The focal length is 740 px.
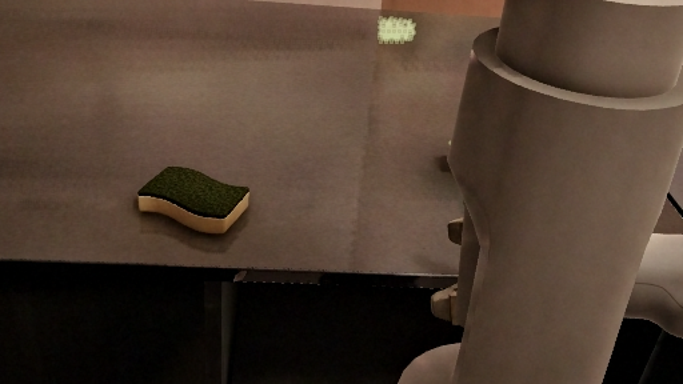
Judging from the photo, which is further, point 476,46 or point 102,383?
point 102,383

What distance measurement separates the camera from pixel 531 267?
1.247 ft

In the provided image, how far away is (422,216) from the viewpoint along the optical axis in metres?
0.90

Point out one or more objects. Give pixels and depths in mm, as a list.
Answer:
- sponge (175, 194): 843 mm

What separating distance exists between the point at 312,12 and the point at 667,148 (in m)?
1.21

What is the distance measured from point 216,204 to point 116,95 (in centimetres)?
36.6

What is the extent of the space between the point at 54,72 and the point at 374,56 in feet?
1.76

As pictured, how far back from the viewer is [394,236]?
86.0cm

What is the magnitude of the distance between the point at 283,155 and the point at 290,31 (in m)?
0.47

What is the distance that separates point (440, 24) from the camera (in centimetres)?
149.9

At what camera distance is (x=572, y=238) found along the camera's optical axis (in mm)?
366

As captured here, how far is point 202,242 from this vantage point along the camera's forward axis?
2.683 feet

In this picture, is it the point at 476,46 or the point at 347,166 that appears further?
the point at 347,166

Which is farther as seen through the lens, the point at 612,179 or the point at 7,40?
the point at 7,40

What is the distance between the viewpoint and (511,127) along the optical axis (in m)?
0.36

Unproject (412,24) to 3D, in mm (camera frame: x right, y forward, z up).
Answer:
(144, 1484, 337)

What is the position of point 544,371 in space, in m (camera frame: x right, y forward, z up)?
(0.113, 0.409, -0.100)

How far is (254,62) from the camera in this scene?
4.109 feet
